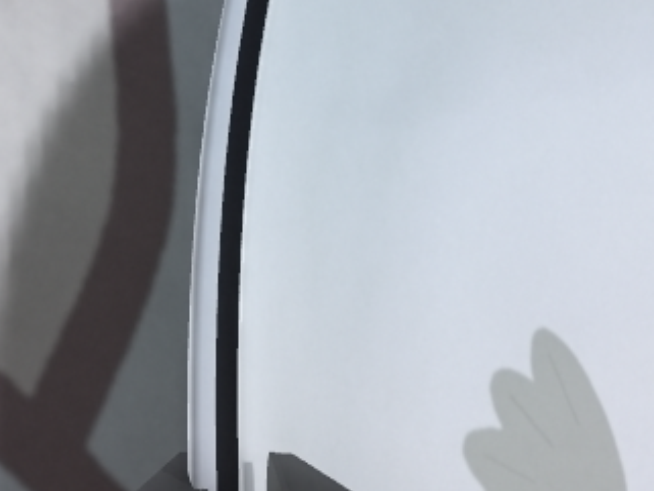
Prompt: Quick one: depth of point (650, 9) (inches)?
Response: 6.6 inches

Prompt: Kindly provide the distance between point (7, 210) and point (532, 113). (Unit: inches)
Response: 2.7 inches

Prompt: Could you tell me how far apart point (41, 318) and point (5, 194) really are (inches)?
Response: 0.7 inches

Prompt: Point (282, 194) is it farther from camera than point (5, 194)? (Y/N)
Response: N

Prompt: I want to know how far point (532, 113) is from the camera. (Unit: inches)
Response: 6.2 inches

